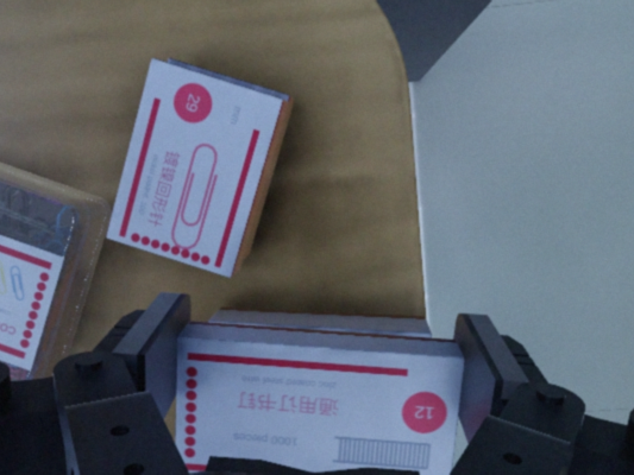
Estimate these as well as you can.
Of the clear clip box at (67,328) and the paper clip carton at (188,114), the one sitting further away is the clear clip box.
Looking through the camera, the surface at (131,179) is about 167 mm away.
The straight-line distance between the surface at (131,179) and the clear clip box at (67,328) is 59 mm.
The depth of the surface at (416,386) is 140 mm.
